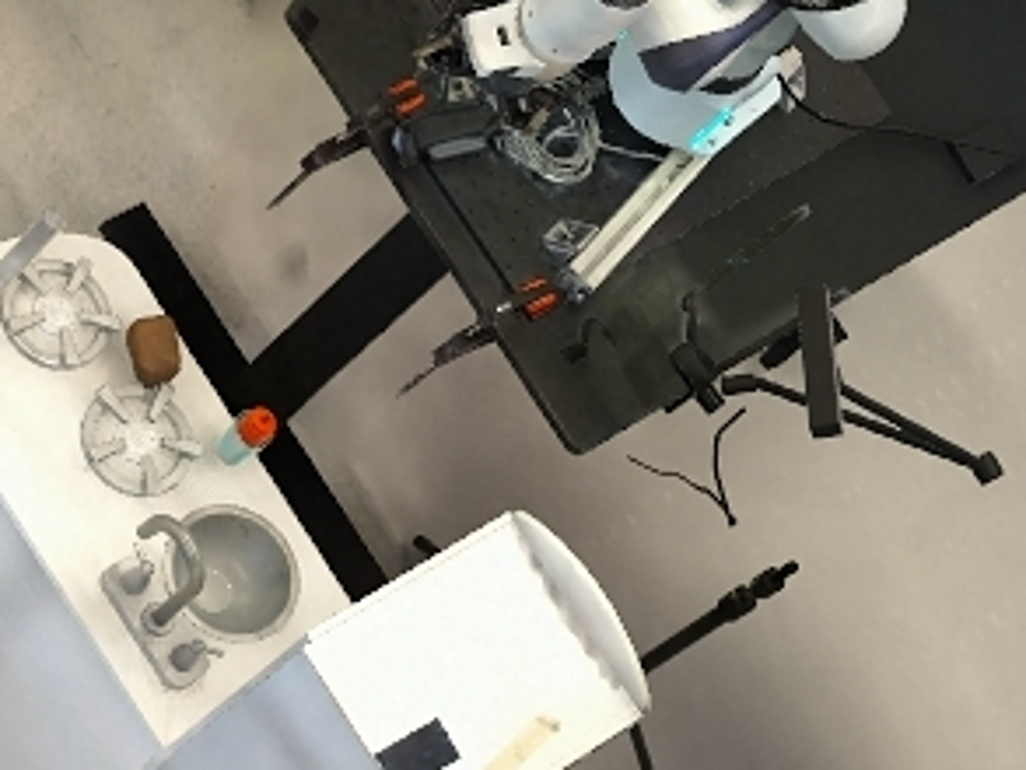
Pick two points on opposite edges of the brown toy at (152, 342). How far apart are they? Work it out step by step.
Physical span ≈ 7.8 cm
Edges: (148, 315), (158, 384)
Span in pixels = √((158 - 148)² + (384 - 315)²) = 70 px
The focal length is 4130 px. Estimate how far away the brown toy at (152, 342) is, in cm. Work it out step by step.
Distance = focal length × physical span / span in pixels = 4130 × 7.8 / 70 = 460.2 cm
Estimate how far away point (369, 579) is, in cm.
511.7
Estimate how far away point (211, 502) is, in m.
4.640
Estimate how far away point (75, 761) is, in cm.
466.9
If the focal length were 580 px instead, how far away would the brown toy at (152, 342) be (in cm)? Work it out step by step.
Distance = focal length × physical span / span in pixels = 580 × 7.8 / 70 = 64.6 cm
